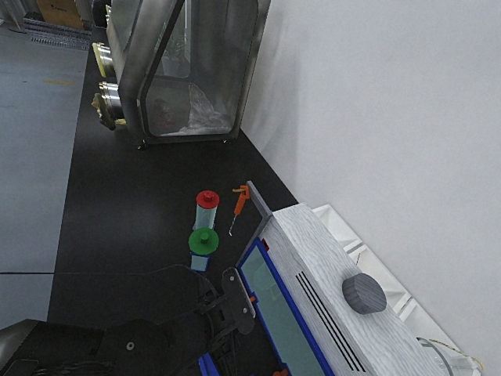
Prompt: Which one is farther, camera-wise: the cupboard or the rectangular jar near (198, 261)?
Response: rectangular jar

Prompt: how far apart the rectangular jar near (198, 261) and the green lid near (207, 240)
(in centimeters) Just the number.
Response: 6.0

Prompt: Estimate the distance between the camera and the hook. (in centimeters) Just the number.
Response: 37.5

